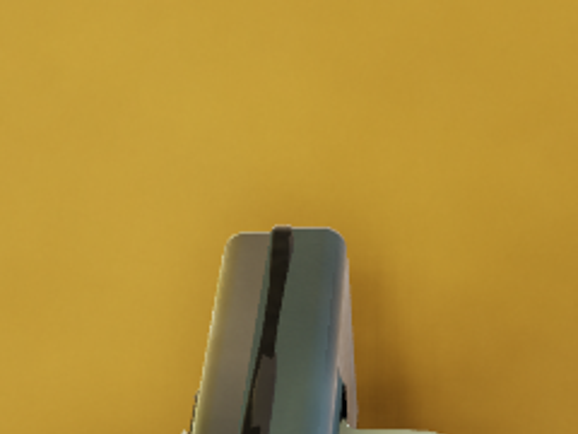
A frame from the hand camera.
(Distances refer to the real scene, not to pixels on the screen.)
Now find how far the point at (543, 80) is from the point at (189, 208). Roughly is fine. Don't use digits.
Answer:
four centimetres
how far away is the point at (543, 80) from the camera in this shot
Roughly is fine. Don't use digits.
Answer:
eighteen centimetres
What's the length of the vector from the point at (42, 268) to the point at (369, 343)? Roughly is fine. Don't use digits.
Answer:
four centimetres
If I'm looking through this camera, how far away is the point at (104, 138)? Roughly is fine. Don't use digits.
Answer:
twenty-one centimetres
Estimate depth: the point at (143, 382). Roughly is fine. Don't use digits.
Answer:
nineteen centimetres
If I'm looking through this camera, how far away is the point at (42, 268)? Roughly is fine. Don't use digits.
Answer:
twenty-one centimetres
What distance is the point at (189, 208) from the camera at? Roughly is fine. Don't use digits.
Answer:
twenty centimetres
